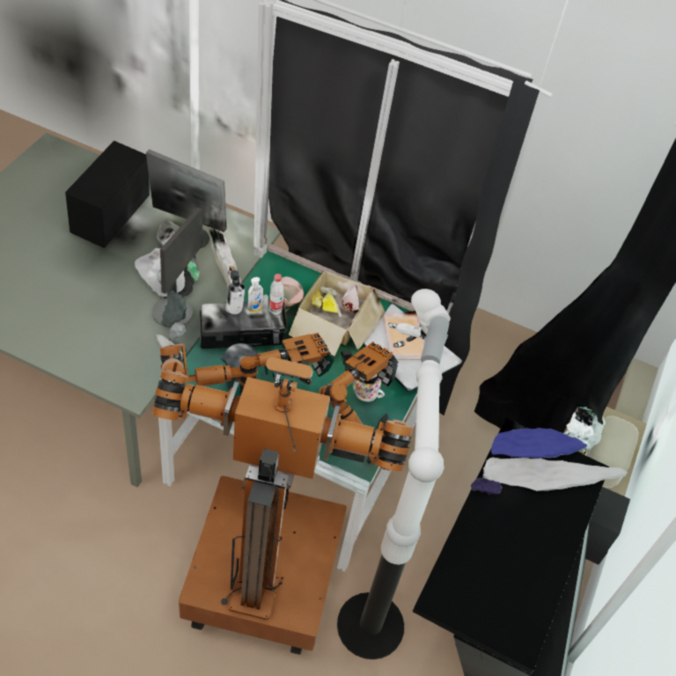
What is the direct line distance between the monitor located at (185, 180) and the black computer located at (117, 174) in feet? 1.3
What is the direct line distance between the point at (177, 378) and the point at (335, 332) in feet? 3.4
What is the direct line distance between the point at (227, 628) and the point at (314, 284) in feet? 5.0
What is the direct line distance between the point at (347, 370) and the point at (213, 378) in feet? 1.7
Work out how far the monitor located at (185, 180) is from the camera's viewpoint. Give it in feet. 13.8
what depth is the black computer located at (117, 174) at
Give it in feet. 14.3
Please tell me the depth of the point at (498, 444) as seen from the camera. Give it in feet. 12.7
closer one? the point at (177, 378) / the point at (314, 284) point at (177, 378)
